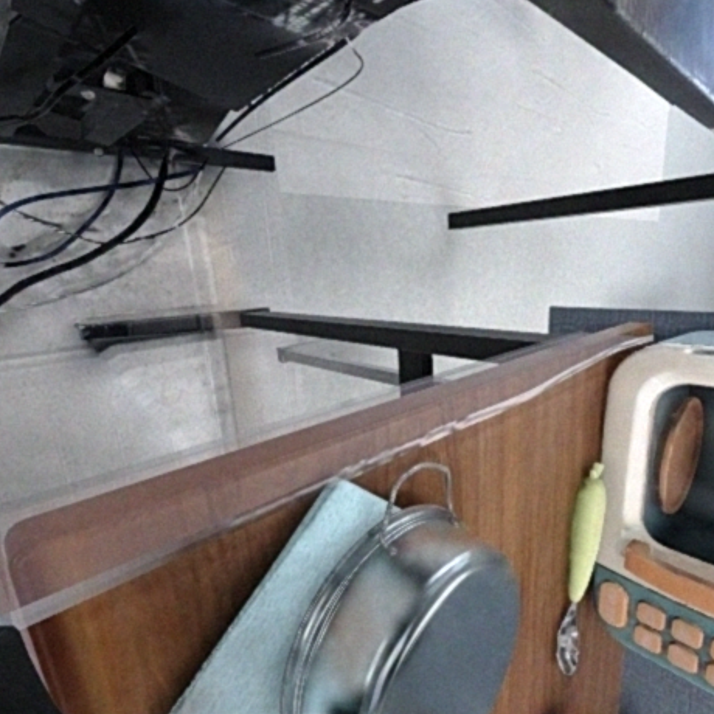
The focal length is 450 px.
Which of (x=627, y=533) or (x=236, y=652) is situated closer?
(x=236, y=652)

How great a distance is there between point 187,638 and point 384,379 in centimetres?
53.5

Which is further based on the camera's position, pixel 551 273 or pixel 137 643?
pixel 551 273

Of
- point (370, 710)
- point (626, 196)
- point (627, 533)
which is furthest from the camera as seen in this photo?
point (626, 196)

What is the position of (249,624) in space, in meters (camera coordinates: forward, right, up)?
(0.131, -0.030, -0.079)

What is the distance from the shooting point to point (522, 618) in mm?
257

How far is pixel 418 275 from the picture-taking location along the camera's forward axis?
1.113m

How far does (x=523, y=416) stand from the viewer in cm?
23.1

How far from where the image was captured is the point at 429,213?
111.3 centimetres

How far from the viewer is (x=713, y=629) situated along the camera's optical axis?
250 millimetres

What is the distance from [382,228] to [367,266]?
0.314ft

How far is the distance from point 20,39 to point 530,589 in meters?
0.537

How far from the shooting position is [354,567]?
141 mm

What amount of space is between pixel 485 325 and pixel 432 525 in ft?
3.976

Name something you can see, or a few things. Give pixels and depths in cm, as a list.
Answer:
- spoon [585,551]: 27.5 cm
- silver metal pot [427,680]: 12.9 cm
- light blue folded cloth [318,547]: 14.1 cm

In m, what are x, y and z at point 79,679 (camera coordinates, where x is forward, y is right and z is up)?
(0.116, -0.067, -0.080)

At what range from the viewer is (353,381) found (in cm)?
102.4

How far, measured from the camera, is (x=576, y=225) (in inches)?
61.92
